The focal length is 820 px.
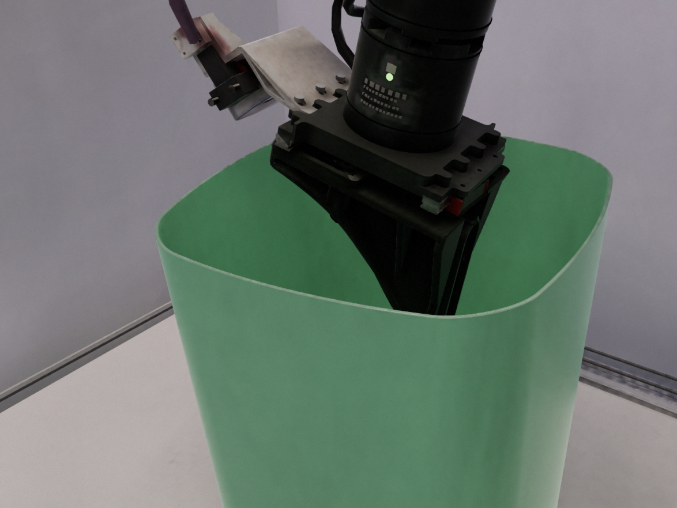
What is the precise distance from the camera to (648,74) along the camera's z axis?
2.085ft

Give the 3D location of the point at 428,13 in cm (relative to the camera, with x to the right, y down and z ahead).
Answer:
(3.8, -10.1, 34.6)

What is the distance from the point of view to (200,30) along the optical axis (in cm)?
41.7

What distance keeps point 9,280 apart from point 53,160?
11.2 cm

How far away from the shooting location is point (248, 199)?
1.643 ft

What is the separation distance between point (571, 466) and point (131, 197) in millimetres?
464

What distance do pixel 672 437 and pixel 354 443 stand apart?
0.364 meters

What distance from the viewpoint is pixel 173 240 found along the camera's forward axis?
1.430 ft

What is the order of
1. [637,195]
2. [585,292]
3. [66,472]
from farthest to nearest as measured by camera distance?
[637,195]
[66,472]
[585,292]

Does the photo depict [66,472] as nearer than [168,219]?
No

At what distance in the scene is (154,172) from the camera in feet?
2.629

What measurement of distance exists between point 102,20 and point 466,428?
0.519 m

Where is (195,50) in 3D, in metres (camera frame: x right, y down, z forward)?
(-0.074, -0.105, 0.423)

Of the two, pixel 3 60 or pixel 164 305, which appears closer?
pixel 3 60

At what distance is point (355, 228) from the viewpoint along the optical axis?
1.391ft

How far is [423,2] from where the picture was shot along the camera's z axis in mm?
344

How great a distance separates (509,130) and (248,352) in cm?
43.1

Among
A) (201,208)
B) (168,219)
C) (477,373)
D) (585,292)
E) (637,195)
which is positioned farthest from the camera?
(637,195)

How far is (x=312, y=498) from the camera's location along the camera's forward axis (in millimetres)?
417

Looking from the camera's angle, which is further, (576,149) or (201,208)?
(576,149)

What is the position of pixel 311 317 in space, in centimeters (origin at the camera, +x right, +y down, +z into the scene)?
(-1.2, 2.7, 35.1)

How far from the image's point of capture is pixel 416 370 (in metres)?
0.344

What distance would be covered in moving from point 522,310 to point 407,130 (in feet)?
0.332
